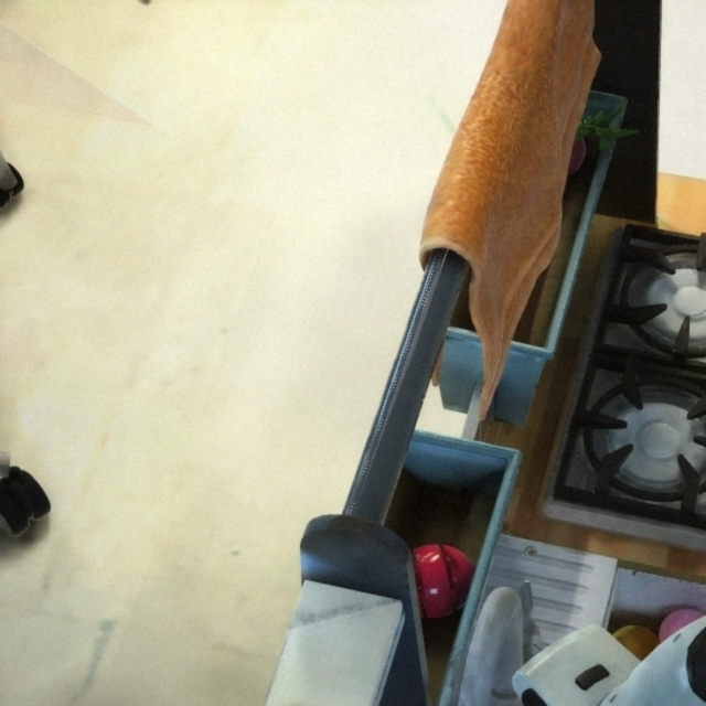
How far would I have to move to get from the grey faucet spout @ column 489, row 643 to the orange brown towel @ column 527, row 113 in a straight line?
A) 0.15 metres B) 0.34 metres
B

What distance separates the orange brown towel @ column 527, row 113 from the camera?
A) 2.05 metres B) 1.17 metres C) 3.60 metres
B

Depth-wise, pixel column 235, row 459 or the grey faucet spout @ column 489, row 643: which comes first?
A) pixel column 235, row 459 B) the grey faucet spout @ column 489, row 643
B

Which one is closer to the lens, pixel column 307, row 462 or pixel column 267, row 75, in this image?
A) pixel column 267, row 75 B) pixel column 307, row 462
B

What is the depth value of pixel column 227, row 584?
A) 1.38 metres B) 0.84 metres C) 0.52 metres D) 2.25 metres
D

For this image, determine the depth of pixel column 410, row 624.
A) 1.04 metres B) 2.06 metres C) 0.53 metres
A

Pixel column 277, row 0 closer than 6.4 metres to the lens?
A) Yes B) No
A

